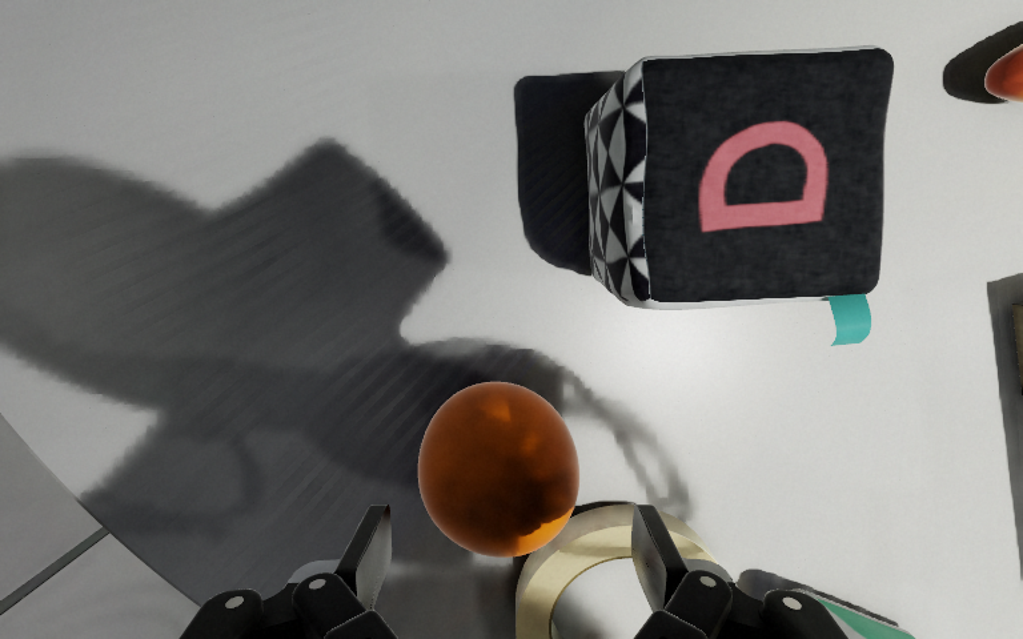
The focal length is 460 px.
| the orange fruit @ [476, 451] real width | 0.06 metres. |
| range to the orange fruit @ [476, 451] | 0.17 metres. |
